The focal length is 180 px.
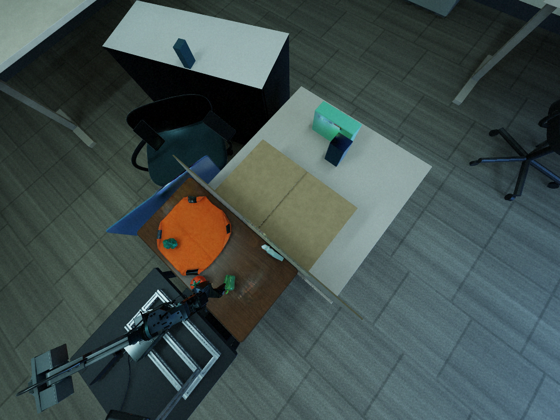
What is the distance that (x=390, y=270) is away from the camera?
4.599ft

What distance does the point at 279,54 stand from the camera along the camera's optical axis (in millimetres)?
1046

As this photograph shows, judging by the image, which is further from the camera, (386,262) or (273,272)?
(386,262)

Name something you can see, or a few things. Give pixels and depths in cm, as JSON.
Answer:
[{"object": "orange cloth", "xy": [197, 225], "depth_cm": 79.1}, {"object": "upright cardboard panel", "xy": [293, 260], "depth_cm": 57.6}]

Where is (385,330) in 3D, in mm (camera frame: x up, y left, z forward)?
(-878, -770, 1311)

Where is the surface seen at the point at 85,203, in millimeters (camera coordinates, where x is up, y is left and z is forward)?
(59, 1835, 1701)

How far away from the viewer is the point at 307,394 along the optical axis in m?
1.254

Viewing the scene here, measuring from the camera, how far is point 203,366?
2.381 feet

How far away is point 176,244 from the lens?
0.759 metres

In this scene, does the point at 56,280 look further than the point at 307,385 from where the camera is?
Yes

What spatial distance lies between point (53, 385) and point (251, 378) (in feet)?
4.227

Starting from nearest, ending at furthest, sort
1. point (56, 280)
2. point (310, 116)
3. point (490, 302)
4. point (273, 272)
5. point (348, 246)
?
point (273, 272)
point (348, 246)
point (310, 116)
point (490, 302)
point (56, 280)

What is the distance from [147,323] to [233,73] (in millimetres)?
1213

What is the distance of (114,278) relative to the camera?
1.523 metres

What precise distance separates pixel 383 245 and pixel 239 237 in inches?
48.23

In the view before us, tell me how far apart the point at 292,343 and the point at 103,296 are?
159.4 centimetres

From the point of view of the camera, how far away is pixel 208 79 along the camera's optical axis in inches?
42.31

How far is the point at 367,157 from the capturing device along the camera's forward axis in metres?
0.937
